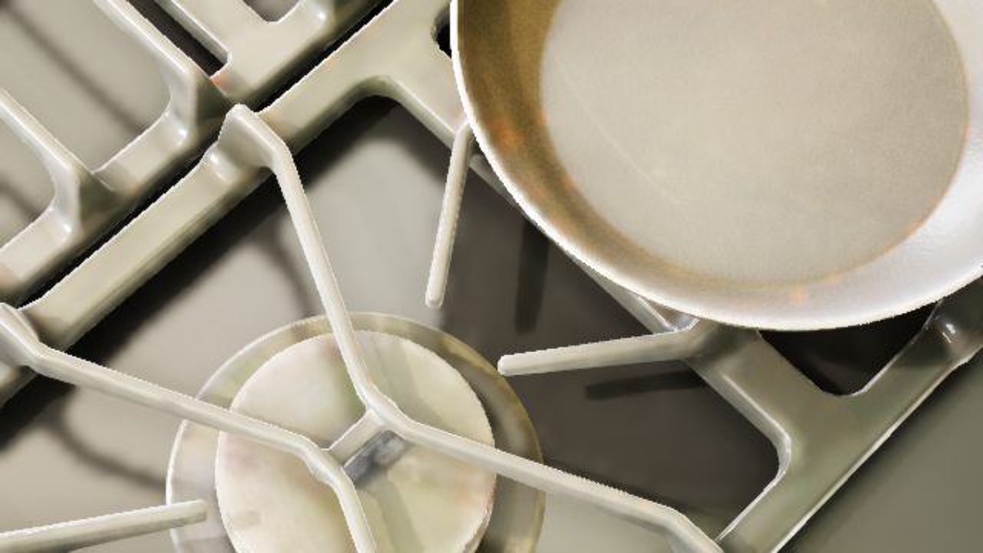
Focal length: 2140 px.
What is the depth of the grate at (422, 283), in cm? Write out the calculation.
Physical span ≈ 24.5 cm
Endpoints: (173, 186), (867, 457)
Apparent span = √((867 - 173)² + (457 - 186)²) = 745 px
Depth = focal length × physical span / apparent span = 2140 × 24.5 / 745 = 70.4 cm
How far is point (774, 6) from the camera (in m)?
0.72
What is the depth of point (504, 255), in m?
0.74
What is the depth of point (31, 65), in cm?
76.0
